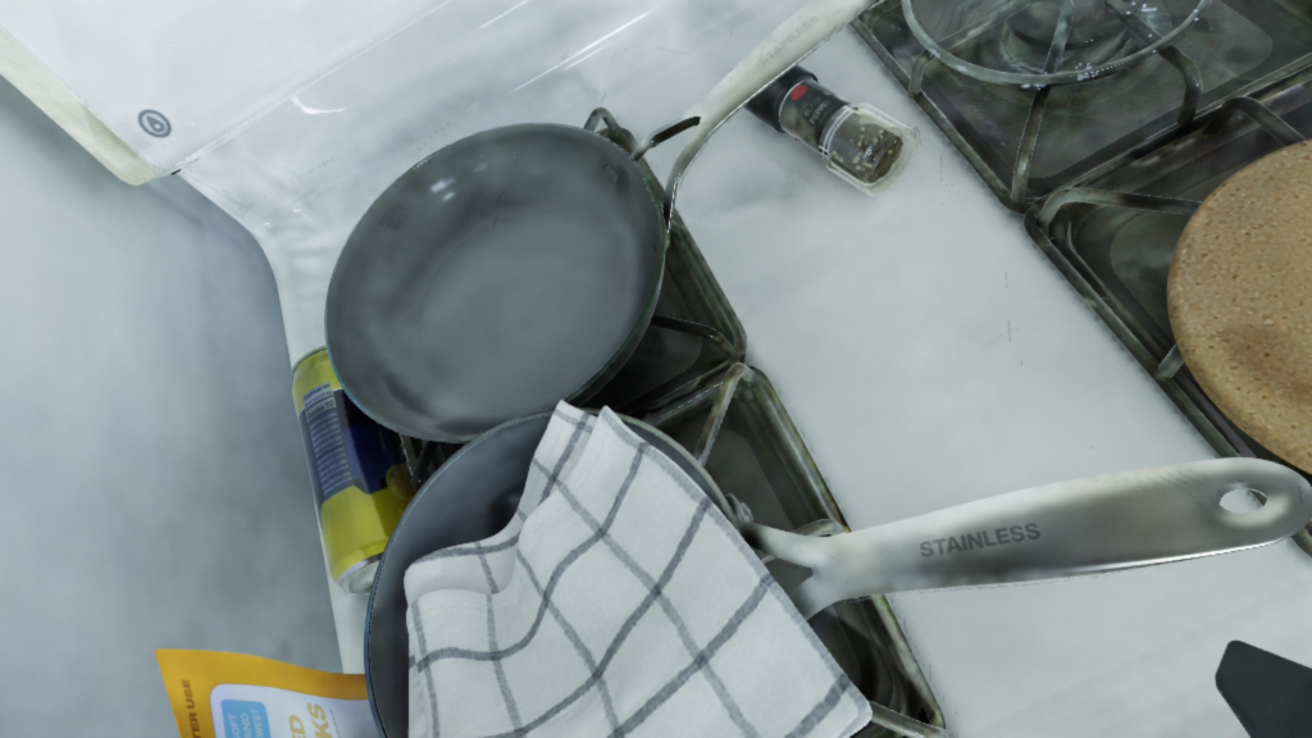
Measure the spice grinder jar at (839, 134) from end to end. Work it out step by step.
Physical size ≈ 8.7 cm
Opposite edges: (781, 105), (906, 168)
Size in pixels = √((906 − 781)² + (168 − 105)²) = 140 px
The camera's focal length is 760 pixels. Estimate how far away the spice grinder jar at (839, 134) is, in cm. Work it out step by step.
Distance from the camera = focal length × physical size ÷ size in pixels = 760 × 8.7 ÷ 140 = 47.2 cm
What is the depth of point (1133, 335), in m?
0.389
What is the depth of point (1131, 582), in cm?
35.2
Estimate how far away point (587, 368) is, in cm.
42.8
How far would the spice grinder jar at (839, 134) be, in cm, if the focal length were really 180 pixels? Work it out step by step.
Distance from the camera = focal length × physical size ÷ size in pixels = 180 × 8.7 ÷ 140 = 11.2 cm
